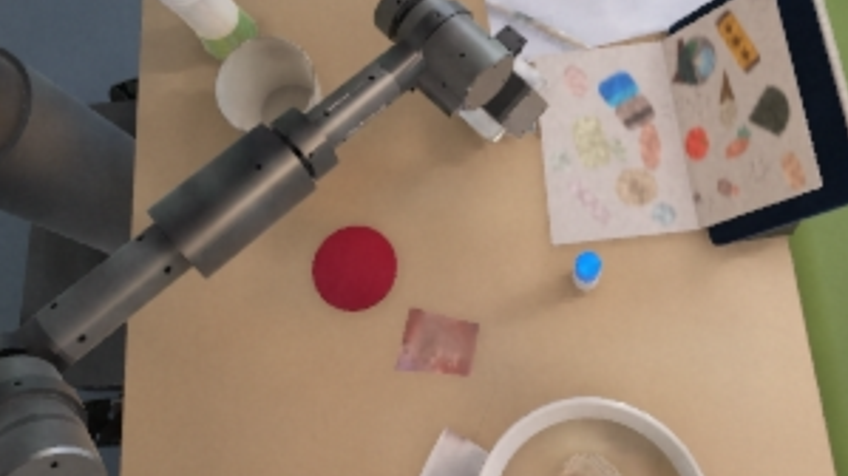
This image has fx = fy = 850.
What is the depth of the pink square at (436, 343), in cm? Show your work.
Actual size ≈ 7.7 cm
Edges: (403, 339), (476, 349)
Size in the image = √((476 - 403)² + (349 - 339)²) = 74 px
Depth = focal length × actual size / size in the image = 850 × 7.7 / 74 = 88.4 cm
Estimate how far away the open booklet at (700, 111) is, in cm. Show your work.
Actual size ≈ 27.2 cm
Edges: (542, 151), (797, 87)
Size in the image = √((797 - 542)² + (151 - 87)²) = 263 px
Depth = focal length × actual size / size in the image = 850 × 27.2 / 263 = 87.9 cm
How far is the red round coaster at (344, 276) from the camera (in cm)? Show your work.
Actual size ≈ 9.2 cm
Edges: (311, 269), (396, 269)
Size in the image = 396 - 311 = 85 px
Depth = focal length × actual size / size in the image = 850 × 9.2 / 85 = 92.0 cm
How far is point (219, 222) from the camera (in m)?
0.534
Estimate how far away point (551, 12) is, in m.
0.990
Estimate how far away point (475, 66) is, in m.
0.585
